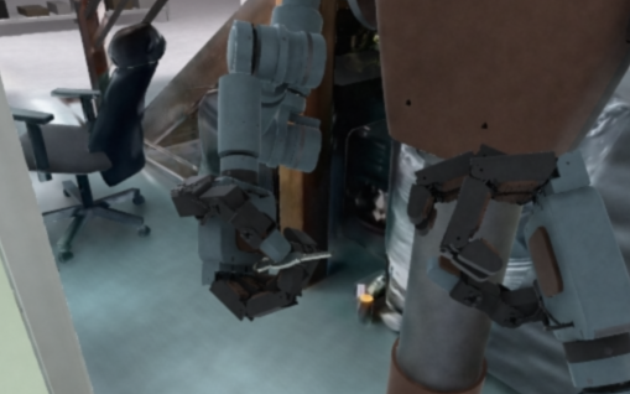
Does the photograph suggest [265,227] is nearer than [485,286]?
No

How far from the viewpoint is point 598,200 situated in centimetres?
30.3

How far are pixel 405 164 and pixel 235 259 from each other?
1408 mm

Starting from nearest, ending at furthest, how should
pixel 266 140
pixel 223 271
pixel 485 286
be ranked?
pixel 485 286 < pixel 223 271 < pixel 266 140

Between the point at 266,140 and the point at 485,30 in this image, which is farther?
the point at 266,140

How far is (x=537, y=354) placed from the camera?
1658mm

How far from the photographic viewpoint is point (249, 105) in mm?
592

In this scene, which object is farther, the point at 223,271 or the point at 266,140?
the point at 266,140

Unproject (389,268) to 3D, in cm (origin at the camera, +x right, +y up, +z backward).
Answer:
(29.9, -28.7, -206.4)

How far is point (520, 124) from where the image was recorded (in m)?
0.524

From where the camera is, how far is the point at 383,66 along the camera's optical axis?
63.7cm

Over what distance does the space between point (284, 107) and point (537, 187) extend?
55.1 cm

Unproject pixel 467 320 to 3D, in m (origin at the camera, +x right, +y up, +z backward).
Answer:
(0.214, -0.173, -0.712)

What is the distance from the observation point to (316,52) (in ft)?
2.041

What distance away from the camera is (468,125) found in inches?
22.16

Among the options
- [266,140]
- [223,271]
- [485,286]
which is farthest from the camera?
[266,140]

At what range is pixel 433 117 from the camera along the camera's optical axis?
593mm

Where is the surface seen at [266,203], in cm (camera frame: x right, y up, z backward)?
(-5.6, -0.9, -61.3)

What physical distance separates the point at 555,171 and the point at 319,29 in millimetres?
607

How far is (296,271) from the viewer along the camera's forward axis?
0.497 meters

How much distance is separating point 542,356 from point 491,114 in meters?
1.382

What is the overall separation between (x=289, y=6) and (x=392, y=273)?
4.610 feet

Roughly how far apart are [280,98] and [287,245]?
0.258 m
